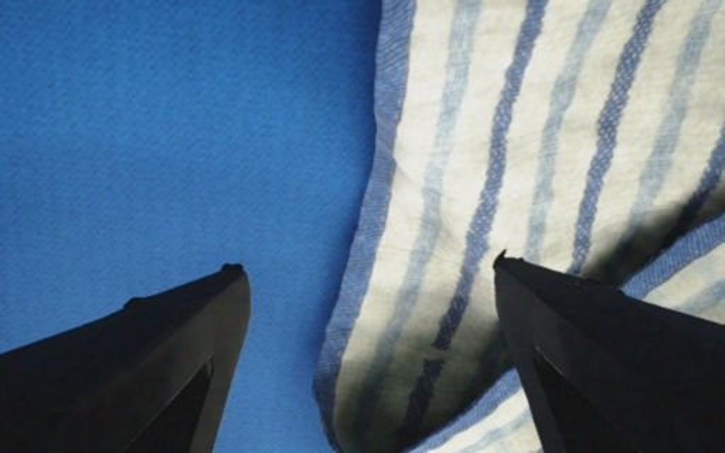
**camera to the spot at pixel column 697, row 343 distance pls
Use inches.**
approximately 4.1 inches

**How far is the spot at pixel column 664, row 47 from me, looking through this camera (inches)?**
approximately 7.0 inches

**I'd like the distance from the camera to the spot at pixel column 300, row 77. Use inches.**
approximately 7.3 inches

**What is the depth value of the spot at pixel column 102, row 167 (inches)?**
approximately 7.7 inches

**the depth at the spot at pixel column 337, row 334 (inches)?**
approximately 8.4 inches

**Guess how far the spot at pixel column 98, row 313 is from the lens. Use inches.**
approximately 8.5 inches

